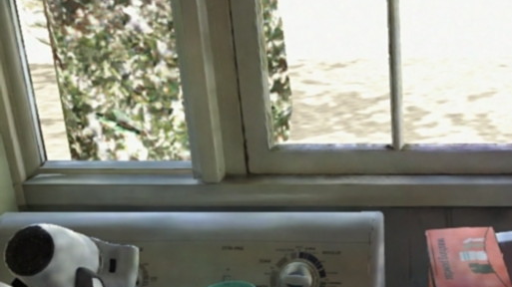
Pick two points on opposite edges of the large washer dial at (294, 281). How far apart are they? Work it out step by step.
Physical size ≈ 6.3 cm
Edges: (278, 281), (316, 281)
Size in pixels = 316 - 278 = 38 px
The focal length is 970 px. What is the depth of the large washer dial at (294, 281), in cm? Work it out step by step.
Depth = focal length × physical size / size in pixels = 970 × 6.3 / 38 = 160.8 cm
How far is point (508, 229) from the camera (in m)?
1.830
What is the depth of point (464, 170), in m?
1.820
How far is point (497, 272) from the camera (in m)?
1.317
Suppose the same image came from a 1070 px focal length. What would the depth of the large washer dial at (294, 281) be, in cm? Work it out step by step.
Depth = focal length × physical size / size in pixels = 1070 × 6.3 / 38 = 177.4 cm
